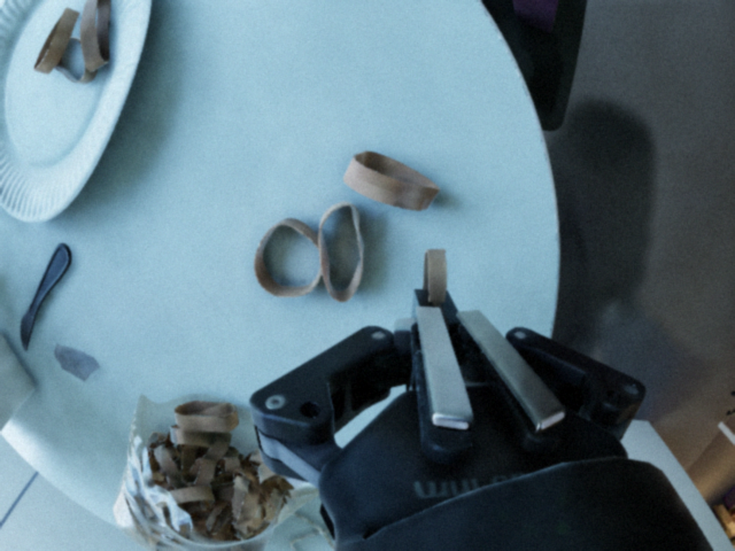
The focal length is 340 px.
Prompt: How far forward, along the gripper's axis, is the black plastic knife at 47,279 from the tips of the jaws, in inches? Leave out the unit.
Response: 1.2

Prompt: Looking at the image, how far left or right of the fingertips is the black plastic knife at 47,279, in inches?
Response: left 11.9

